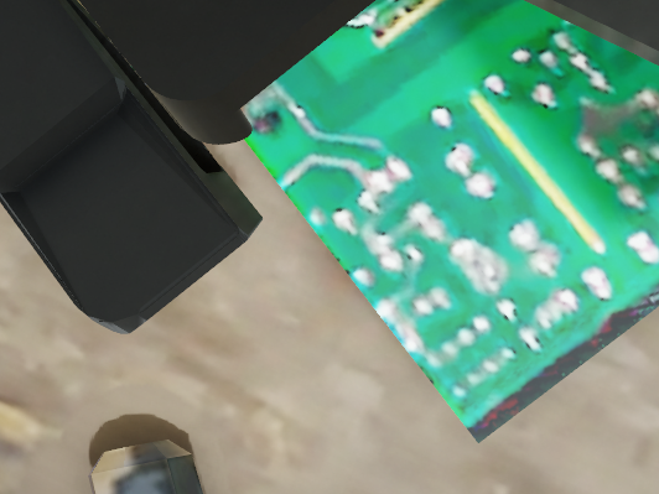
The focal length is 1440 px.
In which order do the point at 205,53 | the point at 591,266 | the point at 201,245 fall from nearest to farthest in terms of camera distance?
the point at 205,53
the point at 201,245
the point at 591,266

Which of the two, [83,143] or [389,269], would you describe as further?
[389,269]

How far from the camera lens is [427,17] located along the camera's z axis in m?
0.23

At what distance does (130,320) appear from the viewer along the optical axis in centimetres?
16.4

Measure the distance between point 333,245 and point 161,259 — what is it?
7.1cm

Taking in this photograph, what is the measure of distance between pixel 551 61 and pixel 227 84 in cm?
10.6

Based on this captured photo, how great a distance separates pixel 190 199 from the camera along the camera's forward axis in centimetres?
16.5

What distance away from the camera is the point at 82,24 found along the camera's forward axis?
0.18 metres

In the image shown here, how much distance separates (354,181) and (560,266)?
3.5 cm

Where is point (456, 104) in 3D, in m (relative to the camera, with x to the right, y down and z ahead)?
(0.020, -0.023, 0.232)

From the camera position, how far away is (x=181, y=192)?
0.17 metres

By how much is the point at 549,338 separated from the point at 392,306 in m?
0.03

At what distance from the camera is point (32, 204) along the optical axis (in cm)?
16.8

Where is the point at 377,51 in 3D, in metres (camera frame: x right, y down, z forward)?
(0.008, -0.032, 0.235)

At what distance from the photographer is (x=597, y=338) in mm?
226

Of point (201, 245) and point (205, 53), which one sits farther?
point (201, 245)

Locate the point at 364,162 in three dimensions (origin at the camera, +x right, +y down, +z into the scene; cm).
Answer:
(0.6, -1.4, 23.3)

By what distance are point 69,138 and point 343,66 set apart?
3.03 inches

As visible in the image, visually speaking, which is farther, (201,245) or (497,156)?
(497,156)

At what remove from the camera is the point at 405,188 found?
0.23 metres

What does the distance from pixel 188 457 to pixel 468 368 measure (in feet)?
0.20

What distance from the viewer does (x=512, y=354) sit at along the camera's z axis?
0.23 meters

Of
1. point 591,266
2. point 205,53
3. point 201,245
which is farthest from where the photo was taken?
point 591,266
